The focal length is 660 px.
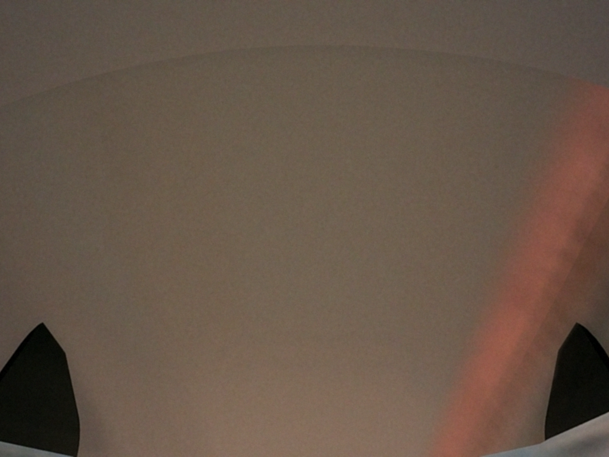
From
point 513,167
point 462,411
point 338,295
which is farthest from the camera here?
point 462,411

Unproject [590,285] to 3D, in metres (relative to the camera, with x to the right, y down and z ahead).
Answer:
(0.030, 0.006, 0.069)

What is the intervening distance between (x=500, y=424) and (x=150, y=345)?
0.055 m

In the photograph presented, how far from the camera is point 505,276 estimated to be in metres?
0.078

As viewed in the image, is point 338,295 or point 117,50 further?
point 338,295

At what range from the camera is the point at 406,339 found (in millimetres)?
93

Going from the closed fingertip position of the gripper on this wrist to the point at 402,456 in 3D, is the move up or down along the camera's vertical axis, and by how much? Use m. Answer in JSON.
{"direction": "down", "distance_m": 0.027}

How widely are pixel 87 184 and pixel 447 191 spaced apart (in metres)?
0.037

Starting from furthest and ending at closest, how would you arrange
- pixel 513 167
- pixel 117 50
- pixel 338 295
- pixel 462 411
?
pixel 462 411
pixel 338 295
pixel 513 167
pixel 117 50

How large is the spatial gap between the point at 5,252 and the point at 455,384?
70 mm

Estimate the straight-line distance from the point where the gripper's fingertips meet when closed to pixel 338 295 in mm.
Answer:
12

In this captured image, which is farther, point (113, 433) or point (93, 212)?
point (113, 433)

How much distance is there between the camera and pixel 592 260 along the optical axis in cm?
6.7

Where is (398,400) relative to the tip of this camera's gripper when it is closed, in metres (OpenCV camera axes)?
(0.015, 0.009, 0.030)

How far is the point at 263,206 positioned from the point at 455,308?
0.104 feet

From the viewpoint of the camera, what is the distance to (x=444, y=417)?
11.6 cm

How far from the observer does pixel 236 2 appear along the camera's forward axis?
19mm

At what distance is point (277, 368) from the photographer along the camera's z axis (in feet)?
0.335

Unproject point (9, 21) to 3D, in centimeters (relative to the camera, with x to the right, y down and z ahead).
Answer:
(-0.8, -0.6, 1.8)

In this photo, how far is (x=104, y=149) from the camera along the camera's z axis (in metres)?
0.064

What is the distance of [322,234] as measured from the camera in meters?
0.074

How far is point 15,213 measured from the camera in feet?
0.213

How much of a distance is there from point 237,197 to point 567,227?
34 millimetres

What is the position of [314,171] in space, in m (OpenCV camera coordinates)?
(0.001, -0.006, 0.065)

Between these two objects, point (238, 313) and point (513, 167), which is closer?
point (513, 167)

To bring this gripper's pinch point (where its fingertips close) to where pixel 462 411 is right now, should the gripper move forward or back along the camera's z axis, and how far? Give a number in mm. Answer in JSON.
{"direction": "forward", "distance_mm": 30}
